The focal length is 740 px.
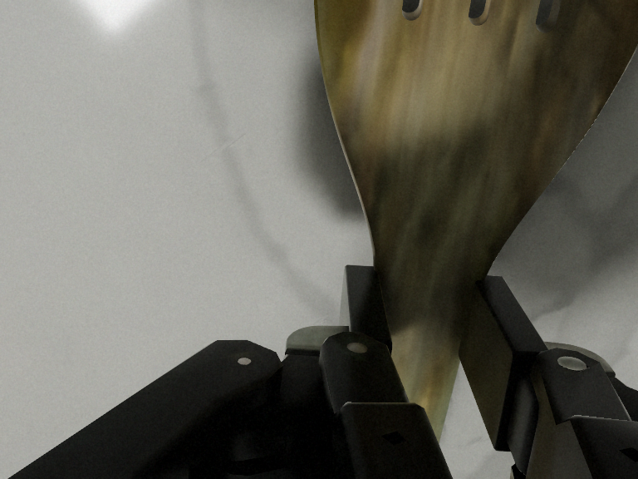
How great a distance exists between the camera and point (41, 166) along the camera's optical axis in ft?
0.621

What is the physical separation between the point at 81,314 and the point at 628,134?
0.506ft

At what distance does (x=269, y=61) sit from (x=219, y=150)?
0.026 m

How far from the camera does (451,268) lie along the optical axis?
160mm

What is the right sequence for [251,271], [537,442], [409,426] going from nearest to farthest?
[409,426] < [537,442] < [251,271]

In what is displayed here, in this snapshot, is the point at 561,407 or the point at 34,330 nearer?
the point at 561,407

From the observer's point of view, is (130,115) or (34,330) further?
(34,330)

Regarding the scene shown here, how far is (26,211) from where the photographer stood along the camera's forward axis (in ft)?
0.641

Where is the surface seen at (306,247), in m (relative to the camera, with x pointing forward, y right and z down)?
(0.200, -0.003, 0.002)

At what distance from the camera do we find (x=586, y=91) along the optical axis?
0.140m

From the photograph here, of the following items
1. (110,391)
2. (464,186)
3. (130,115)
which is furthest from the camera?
(110,391)

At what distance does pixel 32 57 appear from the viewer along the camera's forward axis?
17.6 centimetres

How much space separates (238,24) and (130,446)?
0.357ft

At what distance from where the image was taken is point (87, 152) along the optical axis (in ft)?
0.615

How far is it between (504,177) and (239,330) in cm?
9.6

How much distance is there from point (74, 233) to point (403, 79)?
0.342ft

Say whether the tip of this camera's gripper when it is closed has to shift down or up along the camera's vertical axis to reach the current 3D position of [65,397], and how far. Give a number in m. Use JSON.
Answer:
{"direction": "down", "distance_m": 0.032}

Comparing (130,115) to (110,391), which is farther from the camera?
(110,391)

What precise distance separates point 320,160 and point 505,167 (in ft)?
0.179

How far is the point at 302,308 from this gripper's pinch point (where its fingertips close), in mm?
49

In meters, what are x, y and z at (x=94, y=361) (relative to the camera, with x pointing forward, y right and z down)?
(0.219, -0.066, 0.036)

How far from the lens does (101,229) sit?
198 millimetres

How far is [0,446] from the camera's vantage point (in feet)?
0.772

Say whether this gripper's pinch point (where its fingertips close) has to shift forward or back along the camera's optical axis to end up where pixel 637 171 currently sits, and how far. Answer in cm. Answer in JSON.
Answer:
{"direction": "forward", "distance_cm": 2.0}

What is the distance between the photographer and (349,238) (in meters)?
0.199

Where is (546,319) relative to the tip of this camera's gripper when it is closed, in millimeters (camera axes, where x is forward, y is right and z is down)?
(42, 42, 7)

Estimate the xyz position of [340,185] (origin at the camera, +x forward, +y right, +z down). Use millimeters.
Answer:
(191, 5, -14)
